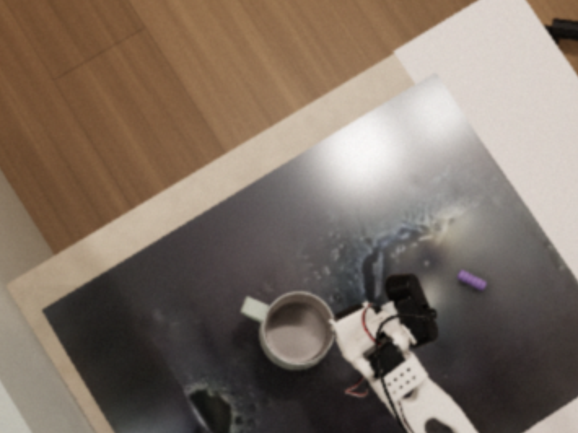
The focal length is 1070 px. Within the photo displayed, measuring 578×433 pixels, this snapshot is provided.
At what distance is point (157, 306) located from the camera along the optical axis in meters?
1.362

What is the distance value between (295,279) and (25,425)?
44.9cm

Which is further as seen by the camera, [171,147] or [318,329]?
[171,147]

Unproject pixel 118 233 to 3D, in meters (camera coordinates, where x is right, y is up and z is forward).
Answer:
(-0.219, -0.022, 1.379)

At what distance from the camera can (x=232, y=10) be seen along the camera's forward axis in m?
2.209

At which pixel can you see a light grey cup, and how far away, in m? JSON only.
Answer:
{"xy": [285, 319], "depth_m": 1.348}

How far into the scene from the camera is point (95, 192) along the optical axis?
2.140 m

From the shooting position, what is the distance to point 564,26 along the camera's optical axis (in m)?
2.108

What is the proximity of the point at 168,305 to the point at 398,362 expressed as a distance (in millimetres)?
392

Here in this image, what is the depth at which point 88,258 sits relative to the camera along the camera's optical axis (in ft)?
4.505

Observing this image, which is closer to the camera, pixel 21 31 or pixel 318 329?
pixel 318 329

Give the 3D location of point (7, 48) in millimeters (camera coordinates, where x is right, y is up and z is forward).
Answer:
(-570, 341, 2190)

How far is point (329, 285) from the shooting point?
136.9 cm

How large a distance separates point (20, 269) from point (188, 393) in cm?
38.7

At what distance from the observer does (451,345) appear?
1357 millimetres

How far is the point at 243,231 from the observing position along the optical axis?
1.380 metres

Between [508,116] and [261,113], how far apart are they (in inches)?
33.09

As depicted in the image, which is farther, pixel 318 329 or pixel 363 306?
pixel 318 329
